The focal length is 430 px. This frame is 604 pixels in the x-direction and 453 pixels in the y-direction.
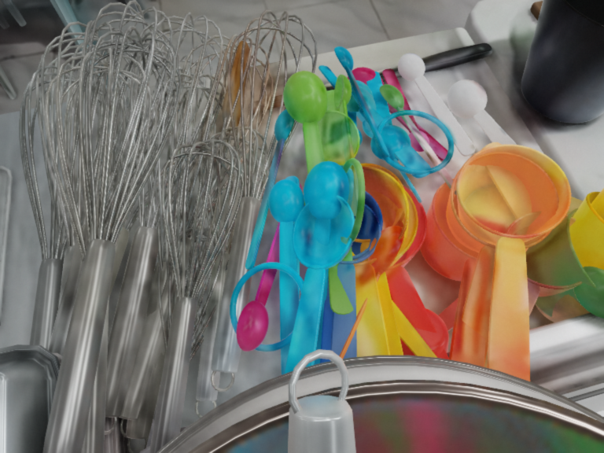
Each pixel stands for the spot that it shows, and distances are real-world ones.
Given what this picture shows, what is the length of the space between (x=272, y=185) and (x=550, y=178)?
0.605ft

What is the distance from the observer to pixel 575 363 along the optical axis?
0.263 metres

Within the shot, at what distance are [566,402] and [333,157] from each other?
19.4 cm

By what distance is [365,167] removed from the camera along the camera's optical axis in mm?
278

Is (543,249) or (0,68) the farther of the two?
(0,68)

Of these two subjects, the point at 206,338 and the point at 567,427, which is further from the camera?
the point at 206,338

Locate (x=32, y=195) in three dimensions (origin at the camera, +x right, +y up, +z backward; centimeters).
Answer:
(-19.2, 2.2, -30.3)

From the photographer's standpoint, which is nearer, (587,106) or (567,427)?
(567,427)

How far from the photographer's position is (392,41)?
472 millimetres

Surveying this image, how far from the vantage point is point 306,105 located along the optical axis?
27.1 cm

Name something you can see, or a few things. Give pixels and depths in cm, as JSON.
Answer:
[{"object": "large whisk", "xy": [84, 333], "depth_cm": 22.6}, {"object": "blue measuring spoons", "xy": [362, 105], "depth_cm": 30.6}, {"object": "big orange cup", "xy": [503, 350], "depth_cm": 23.7}, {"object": "small whisk", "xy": [169, 381], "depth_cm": 23.9}]

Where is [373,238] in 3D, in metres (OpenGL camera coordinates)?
(0.045, -0.008, -0.269)

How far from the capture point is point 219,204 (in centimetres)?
31.5

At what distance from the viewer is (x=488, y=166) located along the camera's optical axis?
0.301m

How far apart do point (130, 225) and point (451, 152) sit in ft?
0.791

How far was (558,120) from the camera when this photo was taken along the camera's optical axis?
1.346 ft

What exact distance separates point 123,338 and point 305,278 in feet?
0.449

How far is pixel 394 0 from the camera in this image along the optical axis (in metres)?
1.650
